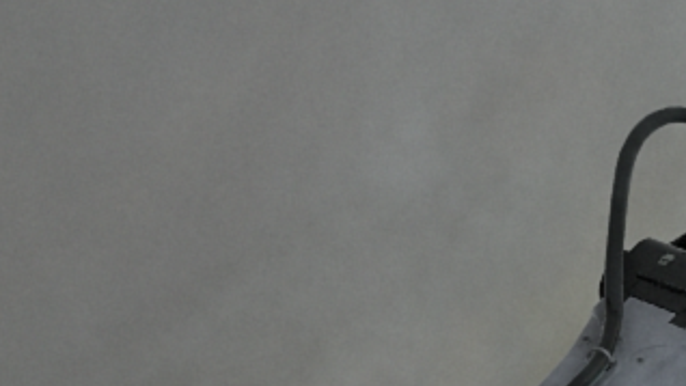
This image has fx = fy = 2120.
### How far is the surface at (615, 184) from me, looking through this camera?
About 1171 millimeters.

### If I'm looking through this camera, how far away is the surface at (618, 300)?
About 1114 millimeters.

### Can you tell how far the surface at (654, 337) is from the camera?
About 1103 millimeters.

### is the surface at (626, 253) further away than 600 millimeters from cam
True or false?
True.

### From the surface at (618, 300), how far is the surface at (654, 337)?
About 28 millimeters.

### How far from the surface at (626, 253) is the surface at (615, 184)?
About 40 millimeters.

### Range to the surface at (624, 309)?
About 1123 millimeters.

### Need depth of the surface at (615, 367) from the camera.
About 1087 millimeters.

